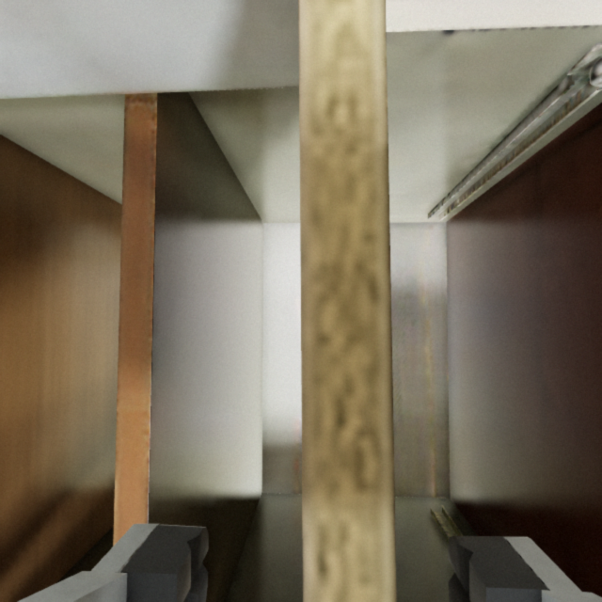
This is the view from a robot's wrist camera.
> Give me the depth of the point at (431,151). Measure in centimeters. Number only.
28.5
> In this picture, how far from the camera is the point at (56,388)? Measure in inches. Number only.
12.5
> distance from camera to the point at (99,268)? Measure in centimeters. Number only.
37.8
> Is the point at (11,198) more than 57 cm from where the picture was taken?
nope
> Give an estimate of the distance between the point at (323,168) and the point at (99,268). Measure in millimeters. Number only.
373
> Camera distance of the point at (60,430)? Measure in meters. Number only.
0.321
